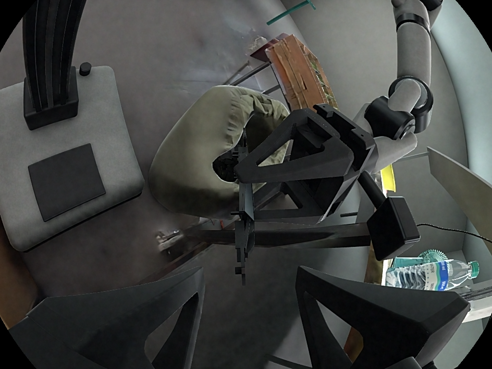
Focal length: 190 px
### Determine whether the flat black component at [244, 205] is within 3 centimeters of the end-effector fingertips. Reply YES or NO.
NO

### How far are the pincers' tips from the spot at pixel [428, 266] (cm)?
From the fingertips, the distance to the spot at pixel [428, 266] comes to 40.0 centimeters.

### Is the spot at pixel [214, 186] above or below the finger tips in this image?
In the image, the spot at pixel [214, 186] is above the finger tips.

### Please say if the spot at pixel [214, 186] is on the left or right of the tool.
With the gripper as reference, the spot at pixel [214, 186] sits to the left.

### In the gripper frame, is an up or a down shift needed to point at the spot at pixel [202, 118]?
For pointing at the spot at pixel [202, 118], the required vertical shift in the tool frame is up.

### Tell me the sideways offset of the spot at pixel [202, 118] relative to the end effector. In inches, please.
In the left-right direction, the spot at pixel [202, 118] is displaced from the claw by 4.0 inches left.

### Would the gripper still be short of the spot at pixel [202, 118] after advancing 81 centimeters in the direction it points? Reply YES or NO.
NO

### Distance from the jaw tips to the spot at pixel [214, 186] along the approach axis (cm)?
To be level with the spot at pixel [214, 186], the gripper must still advance 35.4 centimeters.

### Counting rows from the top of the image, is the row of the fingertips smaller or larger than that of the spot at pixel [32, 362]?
The row number is smaller for the fingertips.

